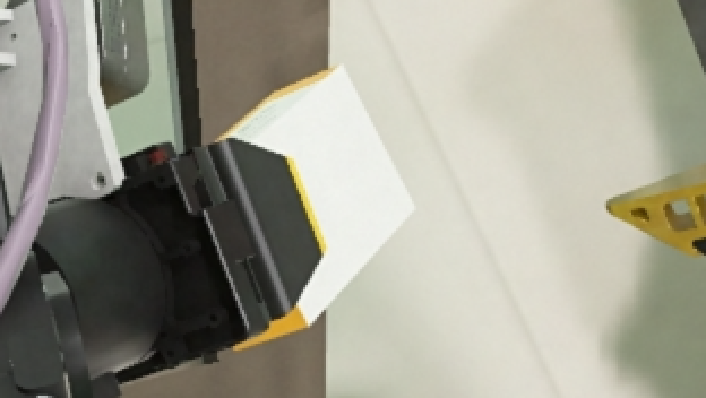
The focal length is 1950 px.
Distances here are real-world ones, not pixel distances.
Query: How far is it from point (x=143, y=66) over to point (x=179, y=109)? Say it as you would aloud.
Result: Eleven inches
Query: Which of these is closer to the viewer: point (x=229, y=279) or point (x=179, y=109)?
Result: Point (x=229, y=279)
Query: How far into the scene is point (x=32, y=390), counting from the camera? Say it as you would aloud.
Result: Seventeen inches
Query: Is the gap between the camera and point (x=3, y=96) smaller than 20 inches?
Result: No
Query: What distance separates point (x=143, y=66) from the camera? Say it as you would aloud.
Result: Twenty-five inches
